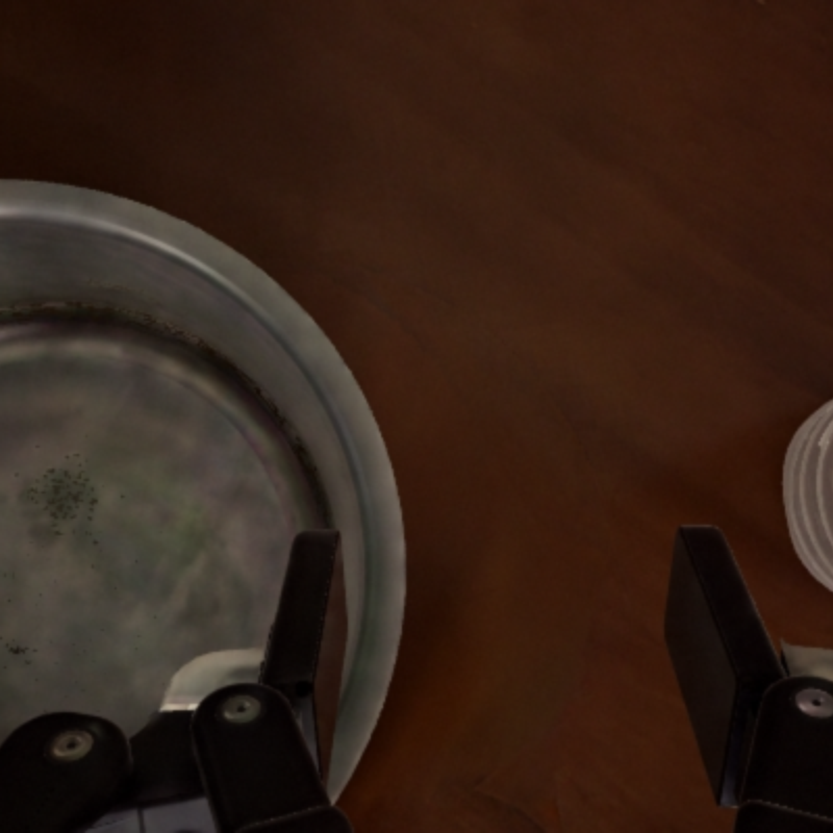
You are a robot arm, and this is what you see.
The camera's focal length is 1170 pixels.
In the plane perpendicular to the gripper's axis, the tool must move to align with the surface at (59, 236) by 0.089 m left and 0.027 m up.
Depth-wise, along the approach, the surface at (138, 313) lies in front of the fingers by 0.123 m.
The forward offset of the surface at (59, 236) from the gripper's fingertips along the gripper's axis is 0.080 m.
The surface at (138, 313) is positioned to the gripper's left.
